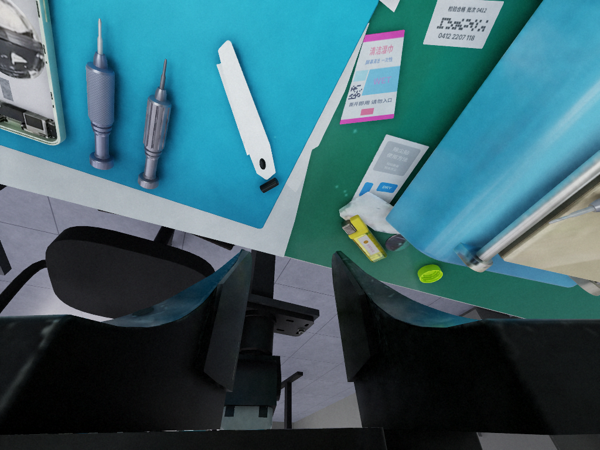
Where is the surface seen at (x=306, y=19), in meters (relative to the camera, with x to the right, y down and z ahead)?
(0.004, -0.137, 0.166)

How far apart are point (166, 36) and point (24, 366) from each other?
8.33 inches

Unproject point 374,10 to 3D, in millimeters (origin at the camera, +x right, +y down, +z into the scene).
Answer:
(50, -142, 166)

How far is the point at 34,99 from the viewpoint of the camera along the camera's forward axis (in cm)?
19.3

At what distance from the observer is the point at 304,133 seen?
0.719 ft

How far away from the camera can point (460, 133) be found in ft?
0.649

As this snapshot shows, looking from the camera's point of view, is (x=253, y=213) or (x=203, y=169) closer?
(x=203, y=169)

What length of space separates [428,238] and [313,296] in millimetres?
1655

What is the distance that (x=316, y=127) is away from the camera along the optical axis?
217 millimetres

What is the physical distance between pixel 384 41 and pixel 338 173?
0.361ft

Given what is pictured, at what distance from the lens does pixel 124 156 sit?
229mm

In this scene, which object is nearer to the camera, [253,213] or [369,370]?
[369,370]

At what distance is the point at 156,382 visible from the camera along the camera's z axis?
0.177ft

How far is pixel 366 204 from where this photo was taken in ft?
0.894

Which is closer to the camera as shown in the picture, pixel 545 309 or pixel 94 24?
pixel 94 24

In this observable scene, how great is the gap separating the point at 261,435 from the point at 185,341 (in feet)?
0.167

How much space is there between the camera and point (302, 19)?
166 millimetres
